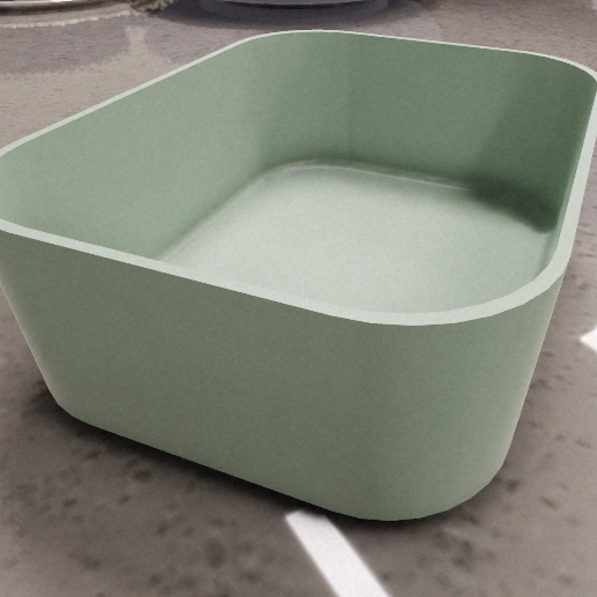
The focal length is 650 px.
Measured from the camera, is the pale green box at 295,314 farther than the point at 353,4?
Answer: No
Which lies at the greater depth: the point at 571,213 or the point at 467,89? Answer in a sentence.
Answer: The point at 467,89 is more distant.
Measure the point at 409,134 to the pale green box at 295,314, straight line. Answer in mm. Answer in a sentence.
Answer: I get 131 mm.
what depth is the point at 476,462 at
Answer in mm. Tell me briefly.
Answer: Close to 98 mm.
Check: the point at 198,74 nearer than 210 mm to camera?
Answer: Yes
